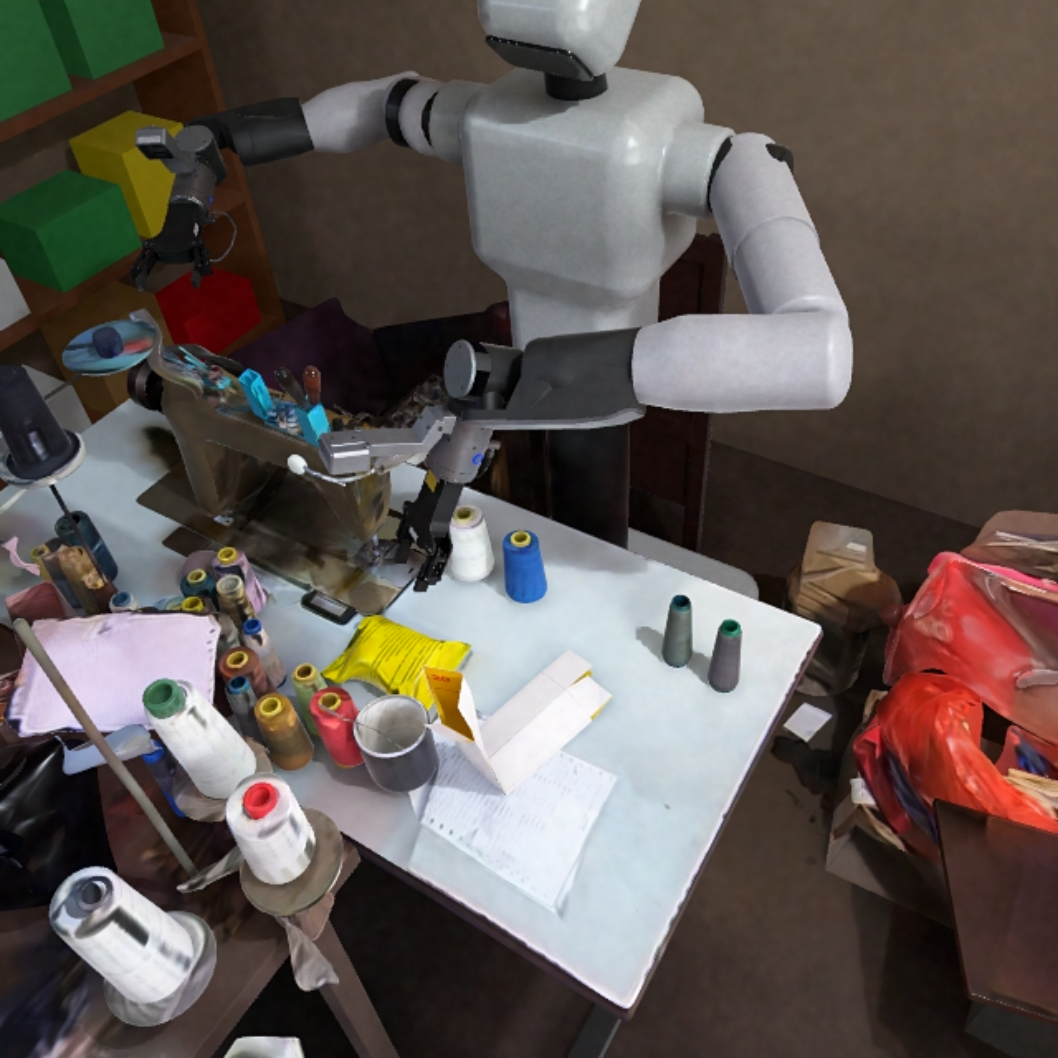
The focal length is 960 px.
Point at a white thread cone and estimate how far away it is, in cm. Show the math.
Position in the image: (257, 822)
Opposite edges: (238, 844), (302, 812)
Apparent size = sqrt((302 - 238)^2 + (844 - 812)^2) = 72 px
True size ≈ 6.3 cm
Depth = focal length * true size / apparent size = 960 * 6.3 / 72 = 84.0 cm
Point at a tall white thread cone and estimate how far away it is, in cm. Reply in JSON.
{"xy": [123, 918], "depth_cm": 78.3}
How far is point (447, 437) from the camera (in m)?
1.006
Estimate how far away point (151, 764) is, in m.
1.011
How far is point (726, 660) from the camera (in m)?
1.117
